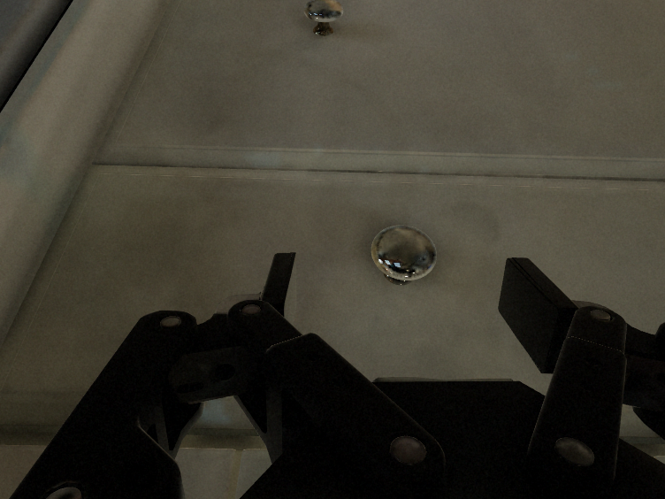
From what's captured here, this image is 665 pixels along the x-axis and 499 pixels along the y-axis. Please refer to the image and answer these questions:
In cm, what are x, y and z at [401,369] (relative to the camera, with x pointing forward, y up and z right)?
(20.1, -5.3, 3.1)

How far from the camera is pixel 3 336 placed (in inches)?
8.46

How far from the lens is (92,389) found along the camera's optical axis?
0.283 feet

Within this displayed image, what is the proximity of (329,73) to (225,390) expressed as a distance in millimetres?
277

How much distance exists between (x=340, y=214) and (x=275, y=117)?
9.4 centimetres

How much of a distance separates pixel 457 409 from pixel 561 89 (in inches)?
12.53

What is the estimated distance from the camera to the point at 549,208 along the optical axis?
0.26 m

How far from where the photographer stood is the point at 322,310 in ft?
0.71

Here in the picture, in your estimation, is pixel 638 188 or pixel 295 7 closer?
pixel 638 188

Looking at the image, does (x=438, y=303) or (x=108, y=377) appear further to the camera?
(x=438, y=303)

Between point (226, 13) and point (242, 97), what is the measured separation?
12.1 cm

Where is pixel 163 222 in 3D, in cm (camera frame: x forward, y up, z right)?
(24.8, 1.5, -9.1)

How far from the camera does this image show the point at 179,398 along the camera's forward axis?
0.11 meters

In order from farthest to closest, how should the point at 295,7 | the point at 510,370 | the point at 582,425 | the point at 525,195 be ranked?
the point at 295,7, the point at 525,195, the point at 510,370, the point at 582,425

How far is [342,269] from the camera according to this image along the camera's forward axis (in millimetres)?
233

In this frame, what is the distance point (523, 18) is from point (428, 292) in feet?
0.99

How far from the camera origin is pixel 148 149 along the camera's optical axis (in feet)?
0.93

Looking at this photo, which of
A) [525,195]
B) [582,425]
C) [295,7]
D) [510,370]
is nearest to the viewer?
[582,425]

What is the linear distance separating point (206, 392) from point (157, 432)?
0.02 meters

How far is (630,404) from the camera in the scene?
4.53 inches

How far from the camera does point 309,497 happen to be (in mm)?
69

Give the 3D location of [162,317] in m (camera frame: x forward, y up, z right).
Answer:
(0.110, -0.016, -0.041)

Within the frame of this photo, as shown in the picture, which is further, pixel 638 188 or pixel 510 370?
pixel 638 188
